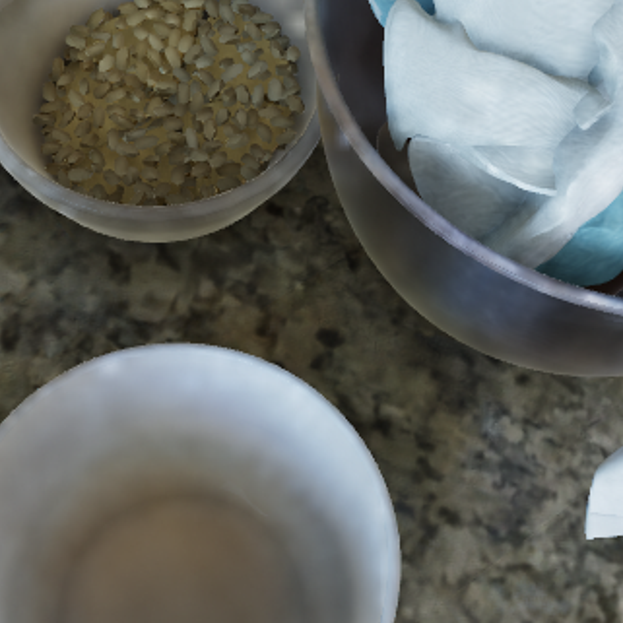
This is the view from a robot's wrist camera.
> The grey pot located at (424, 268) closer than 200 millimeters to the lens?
no
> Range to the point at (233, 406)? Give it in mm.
361
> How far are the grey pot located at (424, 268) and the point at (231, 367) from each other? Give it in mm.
63
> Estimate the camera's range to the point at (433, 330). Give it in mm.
438
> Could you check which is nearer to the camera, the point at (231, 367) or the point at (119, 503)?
point at (231, 367)
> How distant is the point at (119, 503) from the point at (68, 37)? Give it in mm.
181
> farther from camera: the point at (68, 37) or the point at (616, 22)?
point at (68, 37)
